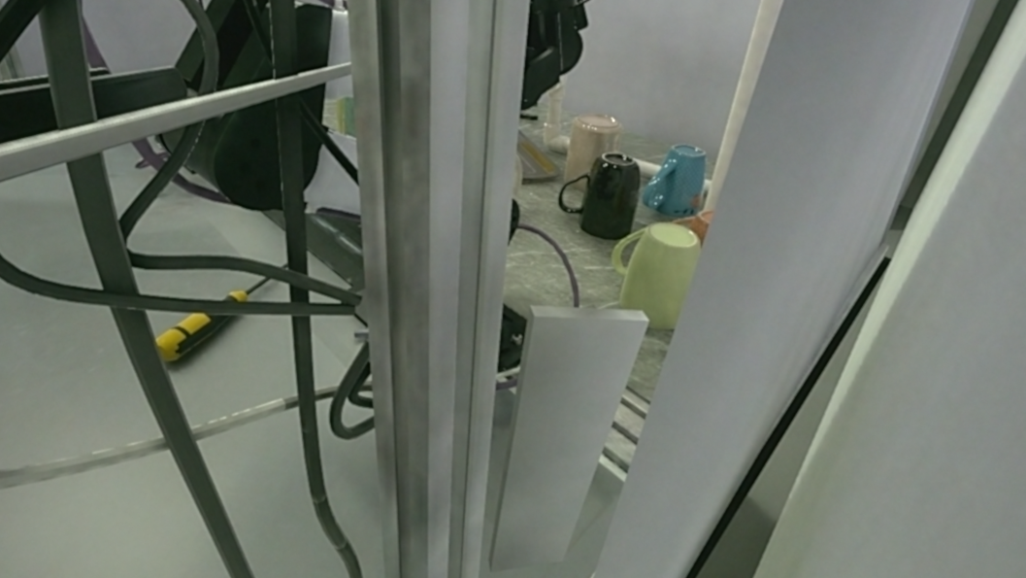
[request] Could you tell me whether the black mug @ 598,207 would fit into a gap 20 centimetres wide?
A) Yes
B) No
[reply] A) Yes
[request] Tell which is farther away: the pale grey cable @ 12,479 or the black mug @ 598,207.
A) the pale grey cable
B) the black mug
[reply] B) the black mug
